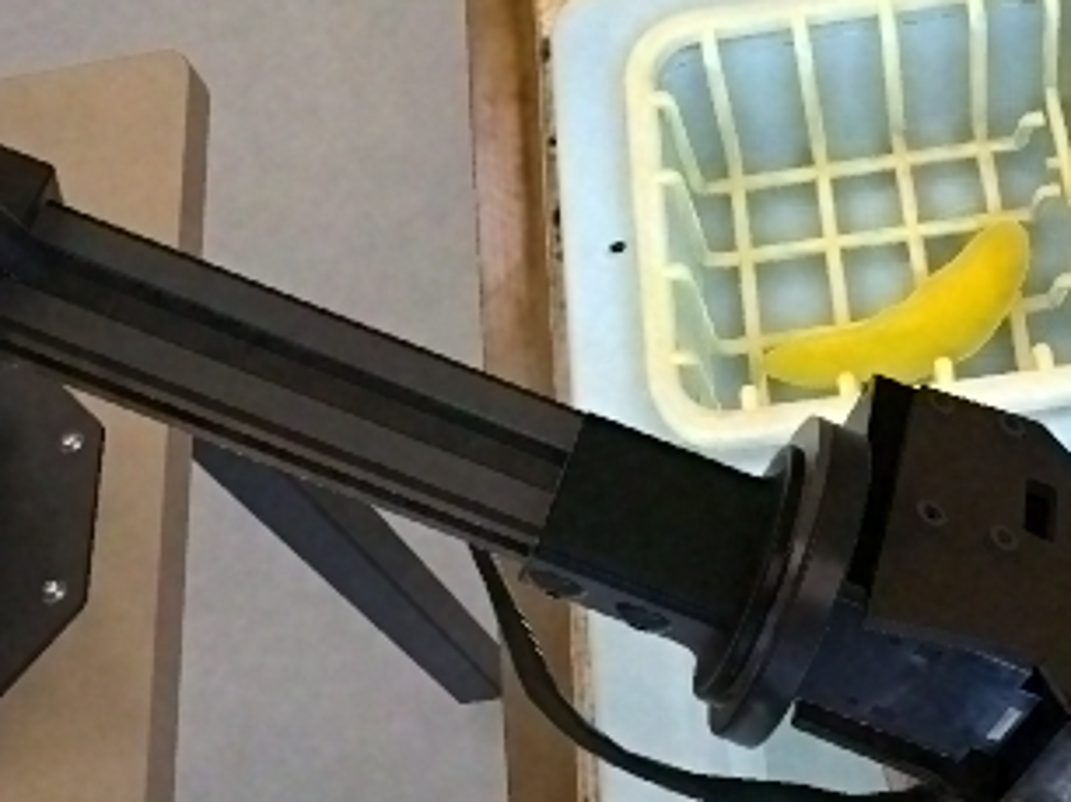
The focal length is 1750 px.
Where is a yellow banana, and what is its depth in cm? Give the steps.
Position in the image: (999, 250)
Endpoints: (815, 385), (1028, 262)
Span in the image = √((1028 - 815)² + (385 - 262)²) = 246 px
Real span ≈ 6.8 cm
Depth = focal length · real span / span in the image = 1750 · 6.8 / 246 = 48.4 cm
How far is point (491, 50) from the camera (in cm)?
62.8
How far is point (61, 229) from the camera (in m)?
0.25
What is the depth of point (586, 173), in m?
0.48
